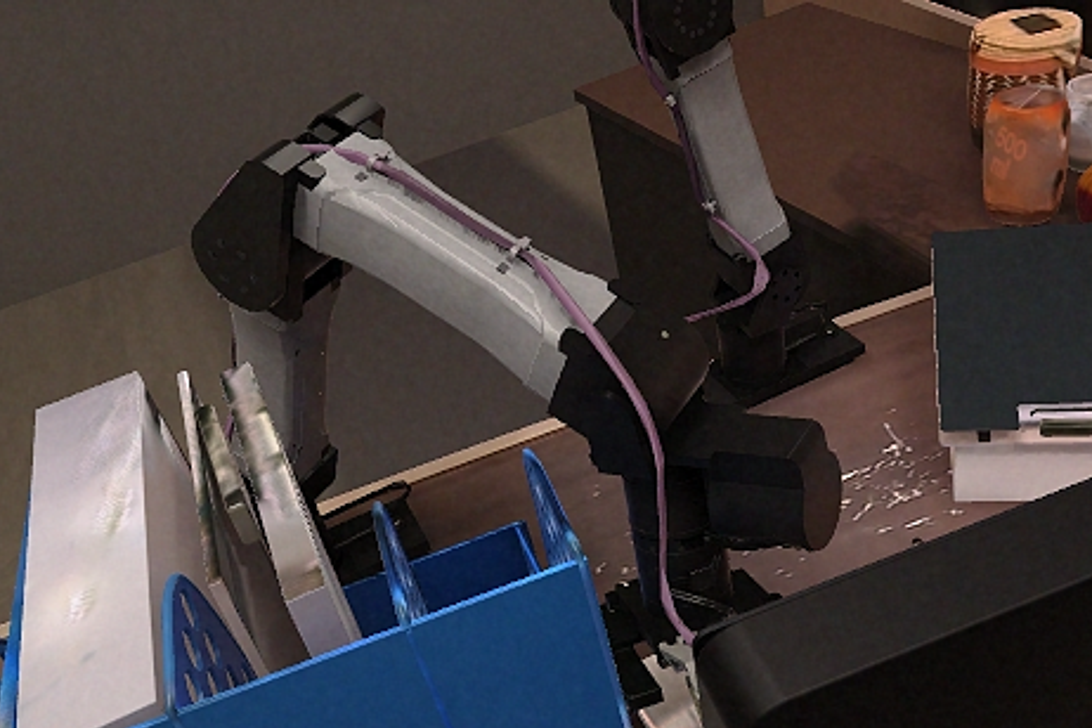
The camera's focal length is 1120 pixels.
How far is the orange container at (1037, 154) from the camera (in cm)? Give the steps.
Actual size ≈ 10.3 cm
Edge pixels: (983, 154), (1067, 154)
Size in the image = 1067 − 983 = 84 px
Distance from the camera = focal length × actual size / size in the image = 1120 × 10.3 / 84 = 137.3 cm
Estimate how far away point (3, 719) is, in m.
0.472
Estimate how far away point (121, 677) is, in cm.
48.2
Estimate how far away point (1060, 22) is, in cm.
154.9
